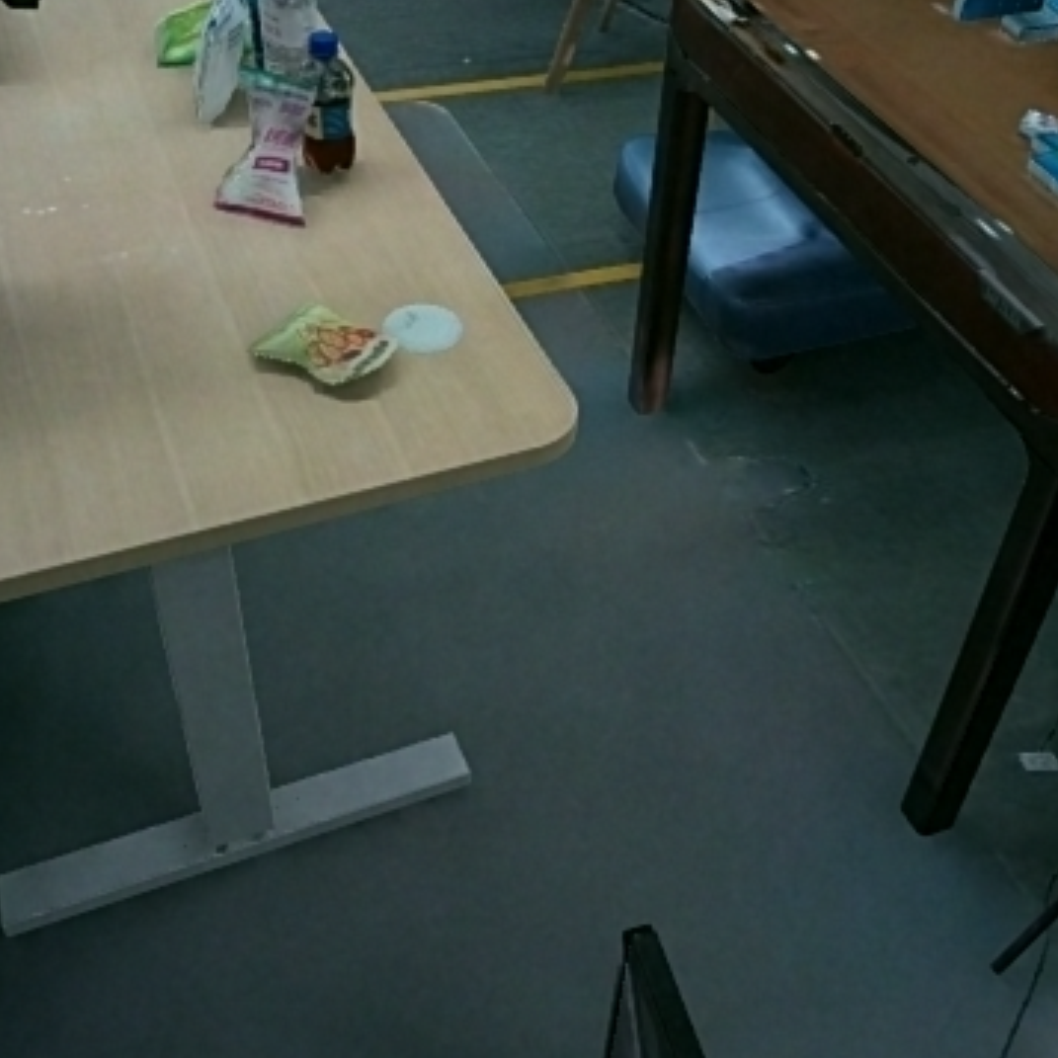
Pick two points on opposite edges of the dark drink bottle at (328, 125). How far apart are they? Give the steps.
Real span: about 12.5 cm
Edge pixels: (324, 56), (332, 171)
Span in pixels = sqrt((332 - 324)^2 + (171 - 56)^2) = 115 px
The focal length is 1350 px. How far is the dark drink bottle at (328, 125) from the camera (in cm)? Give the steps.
Distance = focal length * real span / span in pixels = 1350 * 12.5 / 115 = 146.7 cm
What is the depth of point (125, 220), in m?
1.41
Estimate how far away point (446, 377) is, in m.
1.26
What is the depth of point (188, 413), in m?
1.19
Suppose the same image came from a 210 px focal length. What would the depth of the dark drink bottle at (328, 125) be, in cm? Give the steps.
Distance = focal length * real span / span in pixels = 210 * 12.5 / 115 = 22.8 cm
